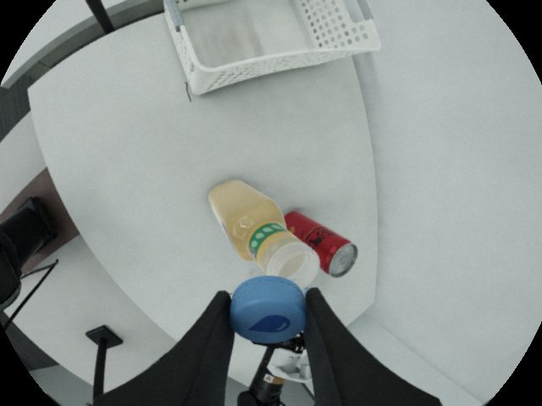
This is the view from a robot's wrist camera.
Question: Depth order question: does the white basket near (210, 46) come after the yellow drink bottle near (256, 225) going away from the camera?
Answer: yes

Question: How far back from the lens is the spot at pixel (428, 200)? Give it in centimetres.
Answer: Looks like 34.2 cm.

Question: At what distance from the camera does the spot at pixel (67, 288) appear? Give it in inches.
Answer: It's 9.6 in away.

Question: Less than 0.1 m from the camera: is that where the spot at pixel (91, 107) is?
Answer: no

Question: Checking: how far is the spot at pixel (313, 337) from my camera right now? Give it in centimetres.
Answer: It's roughly 6.0 cm from the lens.

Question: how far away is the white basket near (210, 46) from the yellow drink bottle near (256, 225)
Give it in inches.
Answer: They're about 10.5 in apart.

